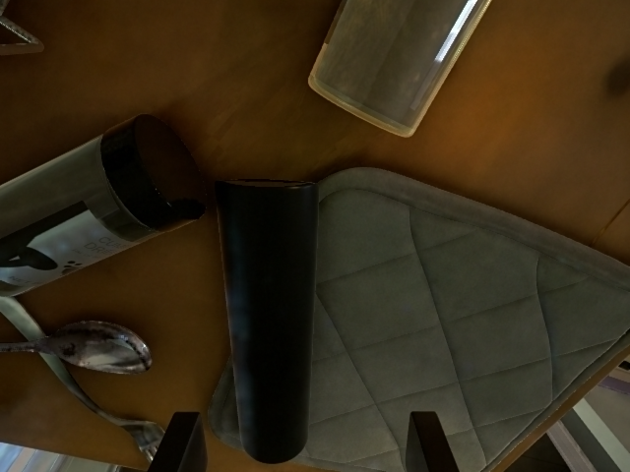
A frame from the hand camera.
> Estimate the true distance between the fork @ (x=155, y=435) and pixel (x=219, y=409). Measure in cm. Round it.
5
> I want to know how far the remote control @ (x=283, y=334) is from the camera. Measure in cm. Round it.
17
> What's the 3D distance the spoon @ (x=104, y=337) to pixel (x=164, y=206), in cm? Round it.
12
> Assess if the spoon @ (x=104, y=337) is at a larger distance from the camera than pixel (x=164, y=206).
Yes.
